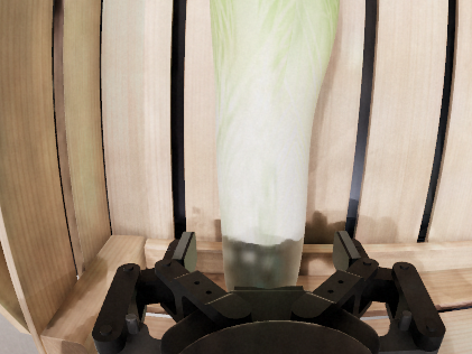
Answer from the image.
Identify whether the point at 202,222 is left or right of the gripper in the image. Left
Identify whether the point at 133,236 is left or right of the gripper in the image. Left
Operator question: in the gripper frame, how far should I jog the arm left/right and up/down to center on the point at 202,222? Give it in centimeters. Left 5.1 cm, then down 1.9 cm
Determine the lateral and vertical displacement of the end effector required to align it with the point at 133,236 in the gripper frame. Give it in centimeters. Left 11.2 cm, then down 3.2 cm
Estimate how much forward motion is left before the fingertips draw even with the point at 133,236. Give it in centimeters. 6.6 cm
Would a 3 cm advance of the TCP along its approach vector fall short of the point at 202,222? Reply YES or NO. YES
